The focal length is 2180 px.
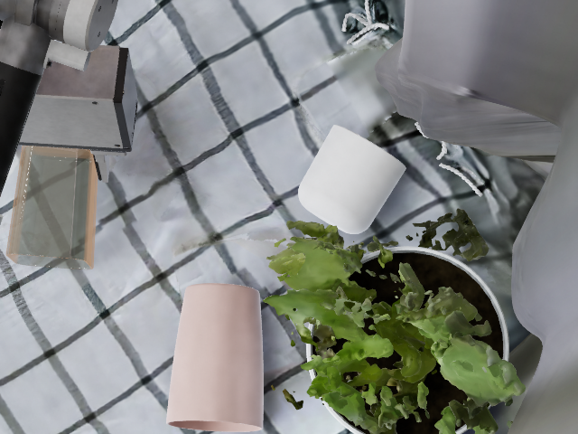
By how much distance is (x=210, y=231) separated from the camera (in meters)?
1.746

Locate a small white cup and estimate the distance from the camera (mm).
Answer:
(333, 187), 1680 mm

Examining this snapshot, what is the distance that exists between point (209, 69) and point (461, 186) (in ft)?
0.736

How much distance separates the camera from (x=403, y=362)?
1.535m

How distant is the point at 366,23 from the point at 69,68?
1.001 feet

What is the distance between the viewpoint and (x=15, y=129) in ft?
4.585

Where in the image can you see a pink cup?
[210,352]

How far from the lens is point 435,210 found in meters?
1.734

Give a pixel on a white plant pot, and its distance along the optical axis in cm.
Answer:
(418, 350), 154.1 cm

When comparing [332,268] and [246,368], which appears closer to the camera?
[332,268]

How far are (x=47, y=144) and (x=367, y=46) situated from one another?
297 mm

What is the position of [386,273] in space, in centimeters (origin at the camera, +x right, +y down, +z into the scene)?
(7.1, 4.1, 158.8)

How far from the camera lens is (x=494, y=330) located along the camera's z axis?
1577mm

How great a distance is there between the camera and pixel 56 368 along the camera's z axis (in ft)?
5.707

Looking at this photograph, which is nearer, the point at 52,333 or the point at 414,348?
the point at 414,348

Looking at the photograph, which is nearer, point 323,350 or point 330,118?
point 323,350

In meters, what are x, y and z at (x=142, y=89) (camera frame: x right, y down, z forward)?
(-0.119, -0.103, 1.763)

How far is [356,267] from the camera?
60.22 inches

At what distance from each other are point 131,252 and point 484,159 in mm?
292

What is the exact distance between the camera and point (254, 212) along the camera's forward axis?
5.728 feet
